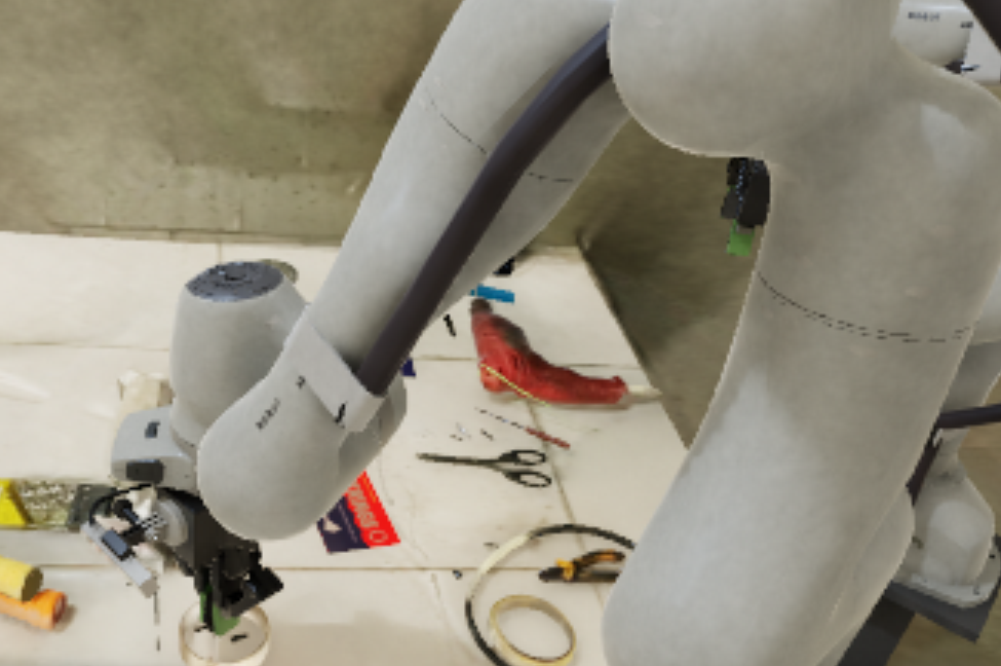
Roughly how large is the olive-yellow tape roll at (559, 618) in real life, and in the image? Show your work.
True size ≈ 9.1 cm
Opposite edges: (498, 601), (563, 665)
Size in pixels = sqrt((563 - 498)^2 + (665 - 601)^2) = 91 px
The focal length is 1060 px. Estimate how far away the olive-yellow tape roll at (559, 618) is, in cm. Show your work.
Distance = focal length * true size / size in pixels = 1060 * 9.1 / 91 = 106.0 cm
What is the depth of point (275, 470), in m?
0.66
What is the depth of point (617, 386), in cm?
137.7
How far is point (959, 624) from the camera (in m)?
1.13
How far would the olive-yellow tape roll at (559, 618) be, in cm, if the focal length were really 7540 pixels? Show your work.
Distance = focal length * true size / size in pixels = 7540 * 9.1 / 91 = 754.0 cm
